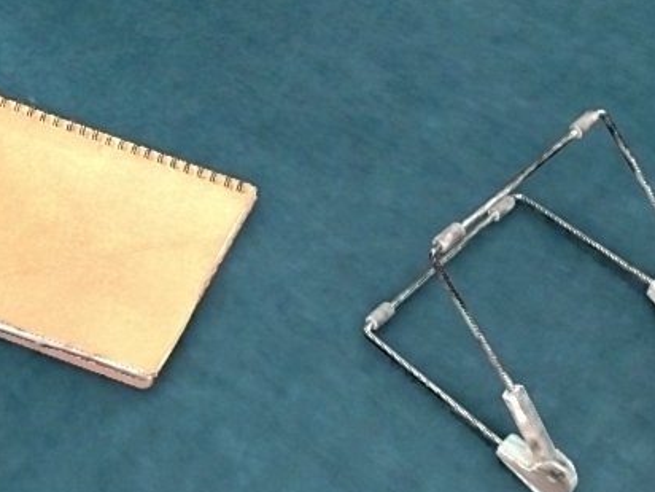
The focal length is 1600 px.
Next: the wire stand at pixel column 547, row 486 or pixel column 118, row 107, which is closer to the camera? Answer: wire stand at pixel column 547, row 486
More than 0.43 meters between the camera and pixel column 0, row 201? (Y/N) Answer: Y
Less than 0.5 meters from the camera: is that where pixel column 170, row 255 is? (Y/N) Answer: N
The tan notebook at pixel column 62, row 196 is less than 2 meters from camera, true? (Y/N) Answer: Y
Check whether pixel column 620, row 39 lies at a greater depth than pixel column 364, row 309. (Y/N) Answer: Y
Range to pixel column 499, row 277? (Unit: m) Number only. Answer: 0.944
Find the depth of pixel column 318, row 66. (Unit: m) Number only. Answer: 1.021
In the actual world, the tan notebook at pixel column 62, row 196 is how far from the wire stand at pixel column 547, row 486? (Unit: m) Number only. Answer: 0.320
